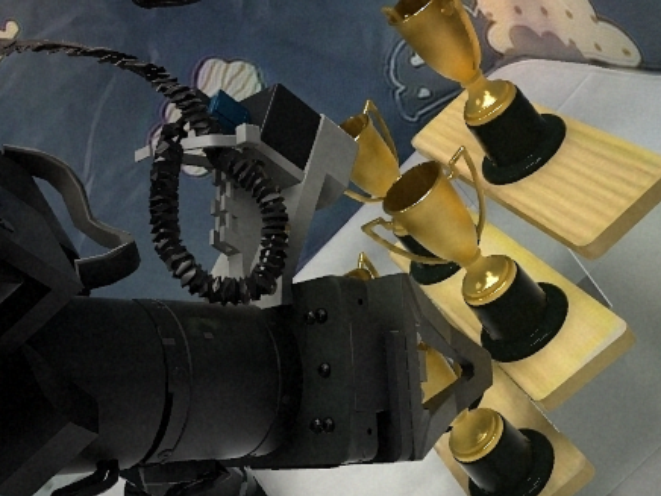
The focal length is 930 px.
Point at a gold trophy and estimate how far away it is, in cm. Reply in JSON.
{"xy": [420, 207], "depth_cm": 39.2}
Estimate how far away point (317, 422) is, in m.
0.322
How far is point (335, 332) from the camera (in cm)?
32.0
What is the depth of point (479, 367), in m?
0.388
